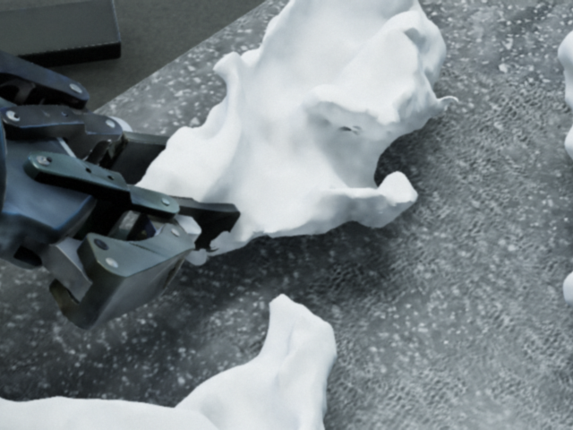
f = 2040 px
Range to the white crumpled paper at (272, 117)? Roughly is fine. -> Approx. 82 cm.
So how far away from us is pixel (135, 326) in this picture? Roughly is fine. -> Approx. 81 cm.
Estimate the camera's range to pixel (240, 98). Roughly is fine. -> Approx. 81 cm.
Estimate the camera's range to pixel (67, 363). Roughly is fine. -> Approx. 80 cm.
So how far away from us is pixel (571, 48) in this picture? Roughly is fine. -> Approx. 84 cm.
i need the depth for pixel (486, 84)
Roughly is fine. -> Approx. 91 cm.
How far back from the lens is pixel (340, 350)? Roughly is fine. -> Approx. 81 cm.
